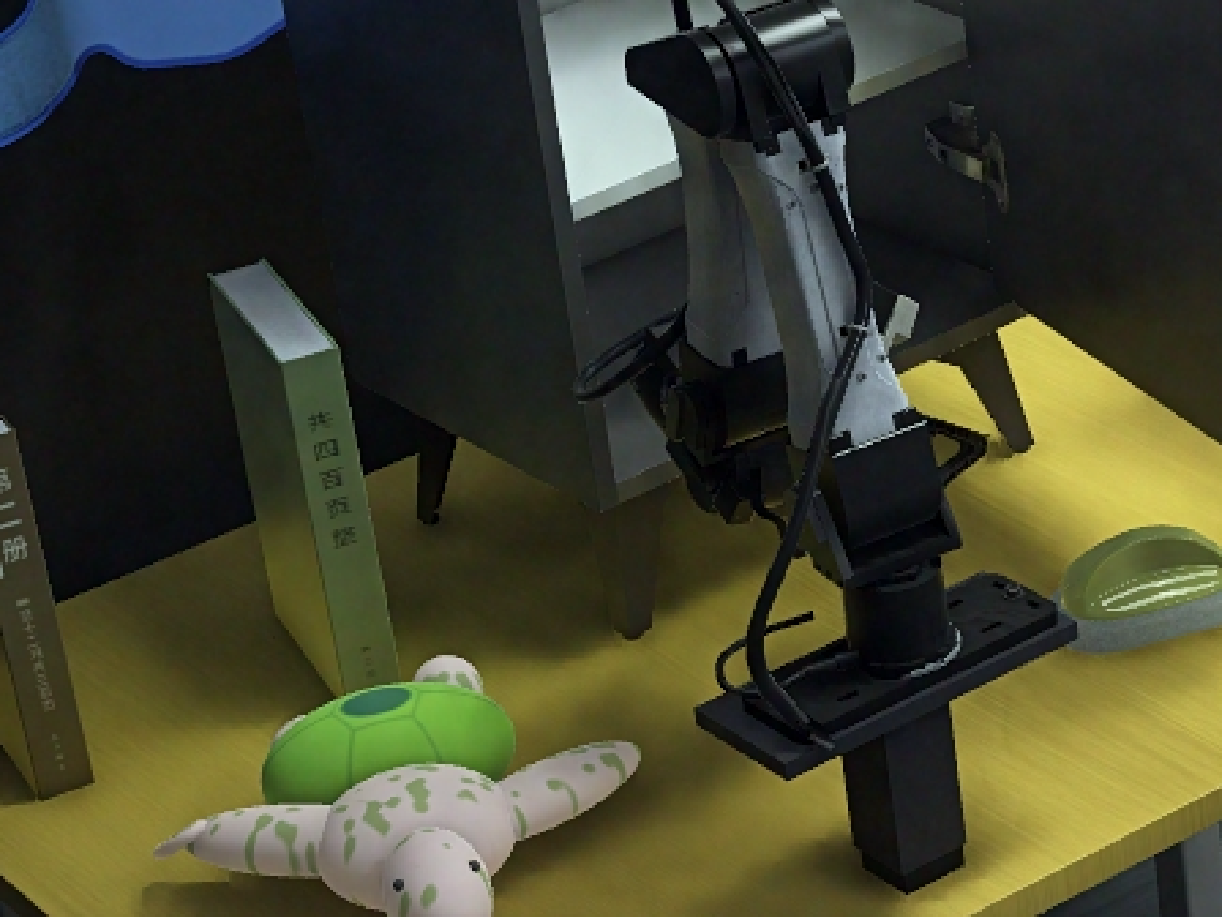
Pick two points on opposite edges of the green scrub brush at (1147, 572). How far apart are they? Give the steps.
Actual span ≈ 7.5 cm
Endpoints: (1137, 529), (1164, 638)
Span in the image = √((1164 − 1137)² + (638 − 529)²) = 112 px
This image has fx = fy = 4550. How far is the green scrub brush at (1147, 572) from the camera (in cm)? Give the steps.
Depth = focal length × actual span / span in the image = 4550 × 7.5 / 112 = 304.7 cm
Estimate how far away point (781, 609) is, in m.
3.147
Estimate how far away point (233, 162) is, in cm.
336.5
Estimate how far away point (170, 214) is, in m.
3.334
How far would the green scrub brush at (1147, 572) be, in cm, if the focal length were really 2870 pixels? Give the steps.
Depth = focal length × actual span / span in the image = 2870 × 7.5 / 112 = 192.2 cm
